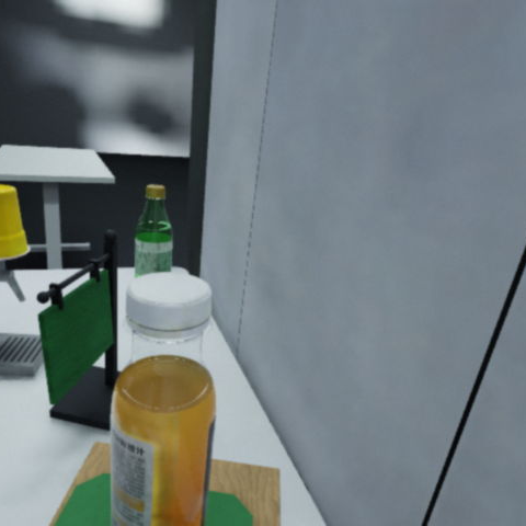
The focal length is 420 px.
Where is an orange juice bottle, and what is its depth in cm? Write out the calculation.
Position in the image: (147, 409)
Edges: (110, 422), (214, 422)
Apparent size = 214 - 110 = 104 px
Real size: about 5.0 cm
Depth = focal length * real size / apparent size = 420 * 5.0 / 104 = 20.2 cm
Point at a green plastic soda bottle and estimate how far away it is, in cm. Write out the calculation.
Position in the image: (161, 232)
Edges: (135, 237), (172, 237)
Apparent size = 172 - 135 = 37 px
Real size: about 6.1 cm
Depth = focal length * real size / apparent size = 420 * 6.1 / 37 = 69.2 cm
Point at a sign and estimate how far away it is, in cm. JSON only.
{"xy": [87, 317], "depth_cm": 45.5}
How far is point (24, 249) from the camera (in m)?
0.555
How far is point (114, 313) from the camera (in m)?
0.524
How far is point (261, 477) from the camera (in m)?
0.334
